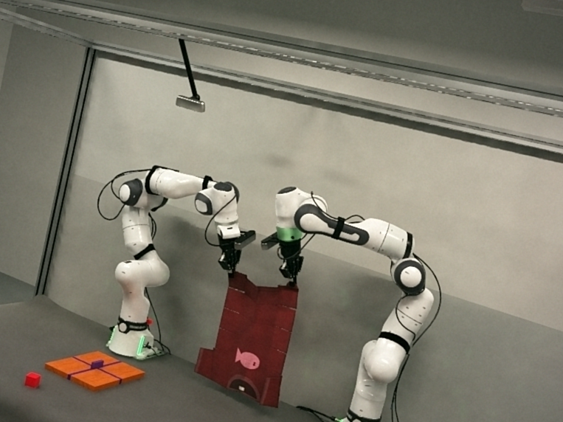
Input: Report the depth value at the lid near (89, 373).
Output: 2.72 m
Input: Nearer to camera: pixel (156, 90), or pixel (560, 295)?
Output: Pixel (560, 295)
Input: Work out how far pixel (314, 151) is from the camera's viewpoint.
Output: 3.00 m
